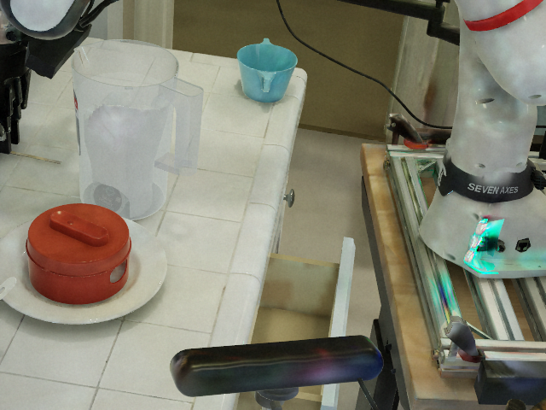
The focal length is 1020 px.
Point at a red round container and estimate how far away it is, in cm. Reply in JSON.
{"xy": [98, 240], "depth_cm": 117.4}
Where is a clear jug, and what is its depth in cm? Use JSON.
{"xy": [124, 171], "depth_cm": 129.0}
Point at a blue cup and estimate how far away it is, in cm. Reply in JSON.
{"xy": [276, 63], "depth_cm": 166.5}
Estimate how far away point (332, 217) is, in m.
2.996
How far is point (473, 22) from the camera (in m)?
1.252
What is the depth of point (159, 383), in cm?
110.8
